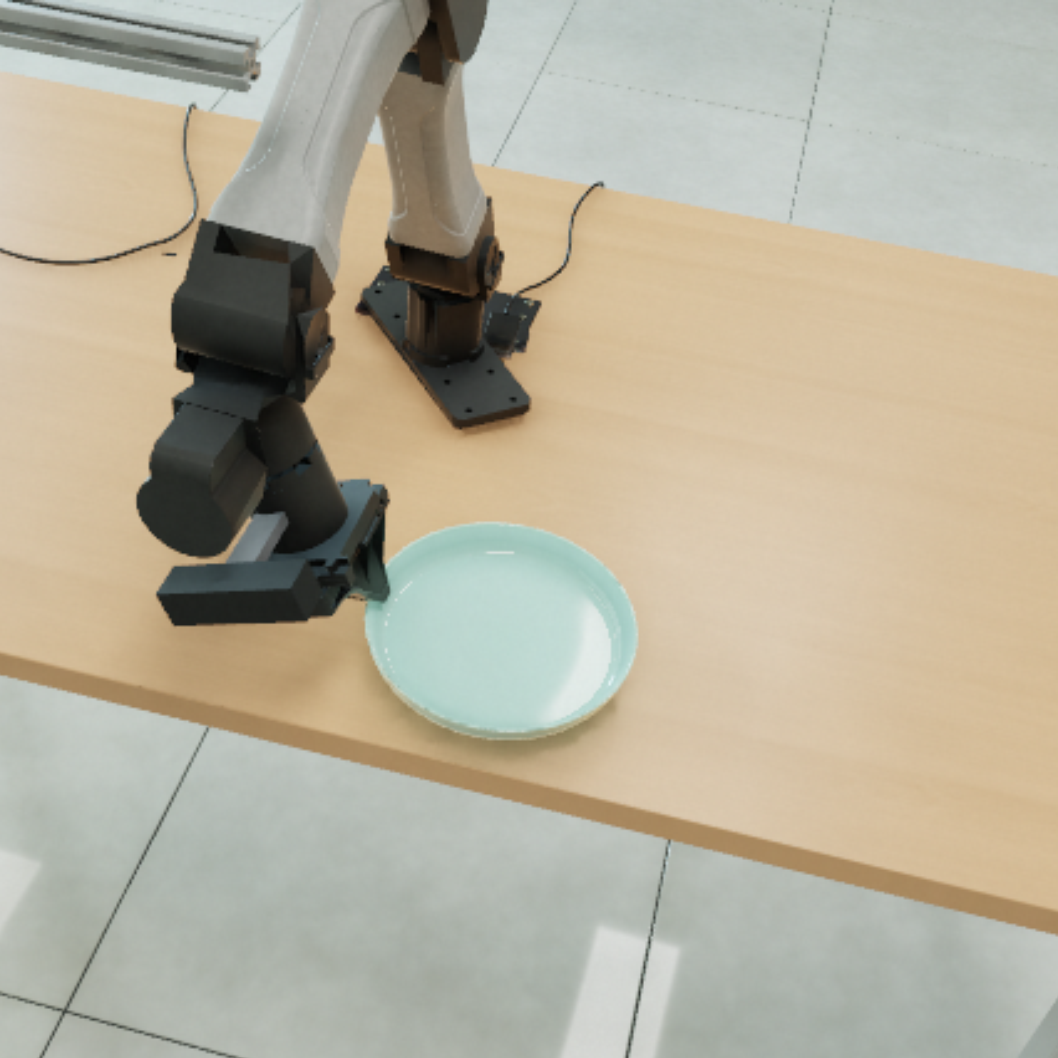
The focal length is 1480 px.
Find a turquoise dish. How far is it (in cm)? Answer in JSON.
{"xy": [453, 627], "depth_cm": 100.1}
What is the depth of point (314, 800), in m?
1.818
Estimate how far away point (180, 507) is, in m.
0.797
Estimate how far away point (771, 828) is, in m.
0.929
